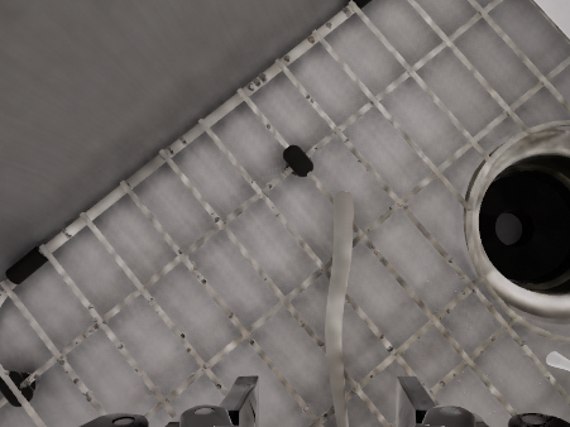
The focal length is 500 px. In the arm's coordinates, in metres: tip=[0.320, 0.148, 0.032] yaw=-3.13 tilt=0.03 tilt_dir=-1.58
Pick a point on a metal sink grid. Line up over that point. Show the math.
Metal sink grid: at (295, 157)
Where the gripper would land: (326, 354)
Error right in the image ≈ -0.017 m
Error up in the image ≈ 0.104 m
Image right, in the arm's axes = (cos(yaw), sin(yaw)) = (cos(-3.13), sin(-3.13)) = (-1.000, -0.012)
Image up, in the arm's axes = (-sin(yaw), cos(yaw)) = (0.012, -1.000)
Move = error right * image right + error up * image up = -0.017 * (-1.000, -0.012) + 0.104 * (0.012, -1.000) = (0.018, -0.104) m
Target = tip + move = (0.320, 0.148) + (0.018, -0.104) = (0.338, 0.044) m
Distance to move = sqrt(0.018^2 + (-0.104)^2) = 0.106 m
Already lined up (within 0.02 m)? 0.106 >= 0.02, so no
